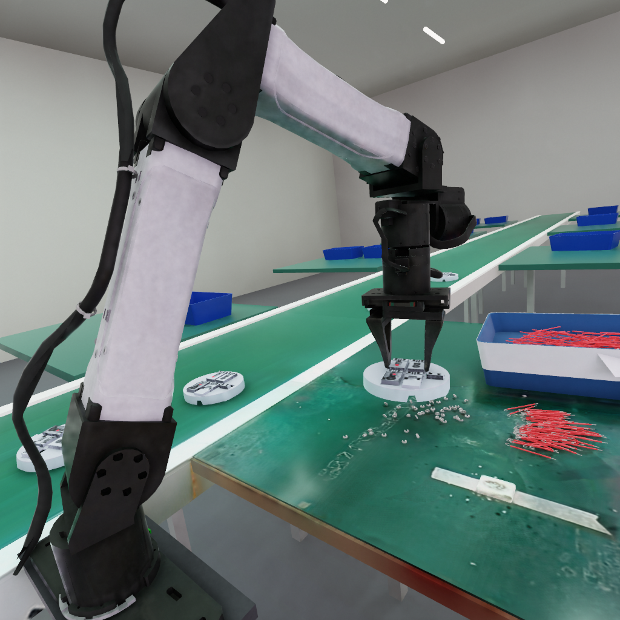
### Give an estimate of the distance between the white block near (495,489) and the surface at (560,358). A rough figure will do.
24 cm

### What distance separates the surface at (166,284) from the white round disc near (396,379)? A rough figure will do.
29 cm

### Tell me: the white block near (495,489) or the surface at (425,133), which is nearer the camera?
the white block near (495,489)

### Of the white round disc near (396,379) and the surface at (201,179), which is a longer way from the camera?
the white round disc near (396,379)

